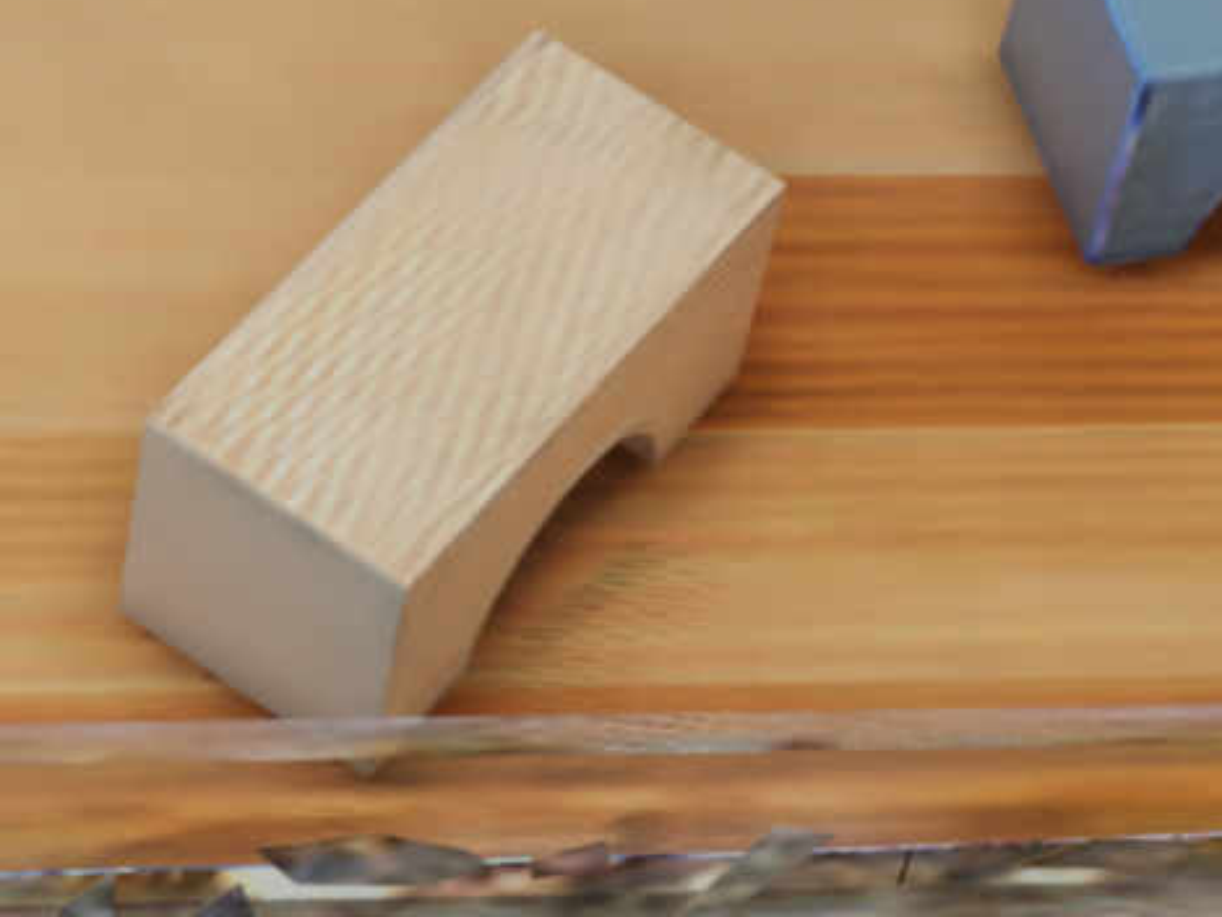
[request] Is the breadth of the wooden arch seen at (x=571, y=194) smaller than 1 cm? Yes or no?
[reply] no
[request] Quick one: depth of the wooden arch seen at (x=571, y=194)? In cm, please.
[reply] 55.9
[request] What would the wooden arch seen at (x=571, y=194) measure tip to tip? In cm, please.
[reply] 6.7
